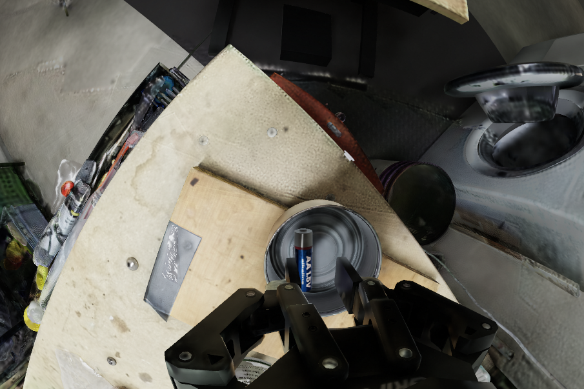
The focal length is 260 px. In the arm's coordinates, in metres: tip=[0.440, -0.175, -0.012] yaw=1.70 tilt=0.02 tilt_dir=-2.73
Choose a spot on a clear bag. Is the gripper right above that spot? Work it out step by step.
Clear bag: at (93, 382)
Going straight down, the gripper lands at: (309, 256)
Gap right in the picture ≈ -0.300 m
Gap up in the picture ≈ -0.225 m
Picture right, in the arm's axes = (cos(yaw), sin(yaw)) = (cos(1.70), sin(1.70)) = (-0.129, 0.992)
Picture up, in the arm's axes = (-sin(yaw), cos(yaw)) = (-0.992, -0.129)
Move = gap right * picture right + gap up * picture up = -0.300 * (-0.129, 0.992) + (-0.225) * (-0.992, -0.129) = (0.262, -0.269) m
Goal = tip + move = (0.440, -0.175) + (0.262, -0.269) = (0.702, -0.444) m
Length of the move = sqrt(0.262^2 + (-0.269)^2) = 0.376 m
Lined up (within 0.02 m)? 0.376 >= 0.02, so no
